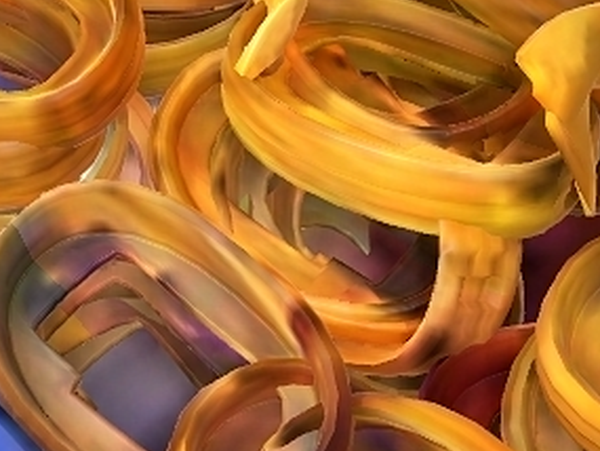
<question>Distance of the surface at x=11, y=350 from camera < 66 centimeters?</question>
<answer>Yes.</answer>
<question>Which is the more faraway one, the surface at x=186, y=441 or the surface at x=47, y=68? Reply in plain English.</question>
<answer>Measured from the camera, the farther of the surface at x=186, y=441 and the surface at x=47, y=68 is the surface at x=47, y=68.</answer>
<question>Compute the depth of the surface at x=211, y=251 in camera coordinates. Reply in plain English.</question>
<answer>The depth of the surface at x=211, y=251 is 38 centimeters.</answer>
<question>Need depth of the surface at x=129, y=296 from the camera. Reply in plain English.</question>
<answer>The range from the camera to the surface at x=129, y=296 is 43 centimeters.</answer>
